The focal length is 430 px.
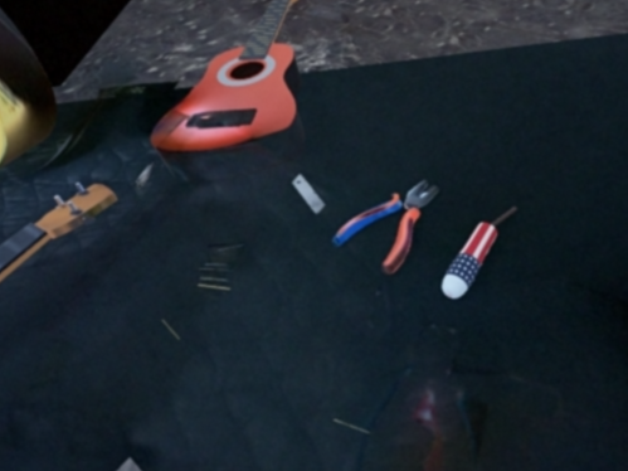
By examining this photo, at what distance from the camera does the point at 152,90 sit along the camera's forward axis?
2.911 ft

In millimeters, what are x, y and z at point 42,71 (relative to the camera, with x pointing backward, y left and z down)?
(-769, 428, -265)

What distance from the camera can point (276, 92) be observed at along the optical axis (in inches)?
26.94

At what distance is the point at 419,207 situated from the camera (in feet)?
1.759

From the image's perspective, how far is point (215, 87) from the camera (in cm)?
73.3

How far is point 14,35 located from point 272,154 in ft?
1.435

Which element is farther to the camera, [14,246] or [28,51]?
[28,51]

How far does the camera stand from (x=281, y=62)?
0.744 metres

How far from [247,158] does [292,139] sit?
7.1 centimetres

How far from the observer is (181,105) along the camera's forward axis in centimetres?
71.9

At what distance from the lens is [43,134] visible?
81.0cm

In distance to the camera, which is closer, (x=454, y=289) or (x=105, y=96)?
(x=454, y=289)

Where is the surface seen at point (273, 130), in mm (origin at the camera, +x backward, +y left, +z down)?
(-620, 52, -148)

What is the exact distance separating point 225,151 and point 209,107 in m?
0.109

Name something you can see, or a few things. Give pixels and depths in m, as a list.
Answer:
- flag handled screwdriver (459, 272): 0.435 m
- pliers (413, 197): 0.543 m

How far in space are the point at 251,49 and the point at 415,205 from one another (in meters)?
0.455

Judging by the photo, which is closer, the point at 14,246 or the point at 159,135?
the point at 14,246

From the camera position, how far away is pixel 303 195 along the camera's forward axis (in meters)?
0.603
